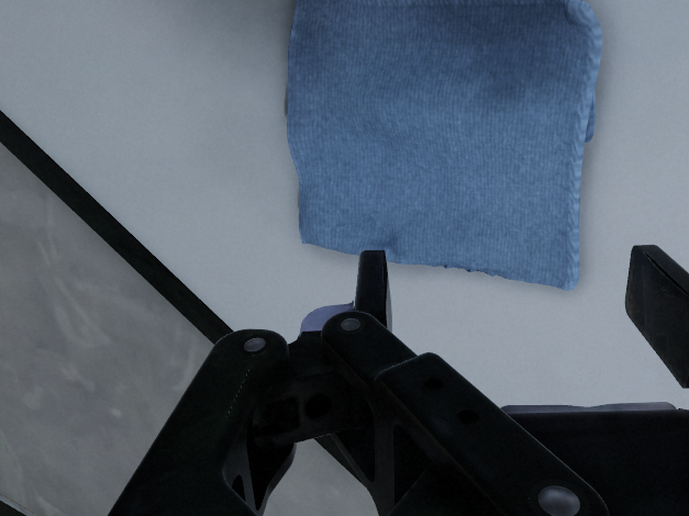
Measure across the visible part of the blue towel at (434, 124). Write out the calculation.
True span ≈ 15.1 cm
Edge pixels: (288, 111), (591, 138)
Apparent span = √((591 − 288)² + (138 − 111)²) = 304 px
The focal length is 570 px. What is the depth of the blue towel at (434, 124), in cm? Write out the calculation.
Distance from the camera = focal length × true span / apparent span = 570 × 15.1 / 304 = 28.3 cm
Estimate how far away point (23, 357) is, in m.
0.49
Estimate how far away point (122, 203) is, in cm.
38.1
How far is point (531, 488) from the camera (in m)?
0.07
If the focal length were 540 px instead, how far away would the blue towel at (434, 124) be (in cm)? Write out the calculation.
Distance from the camera = focal length × true span / apparent span = 540 × 15.1 / 304 = 26.8 cm
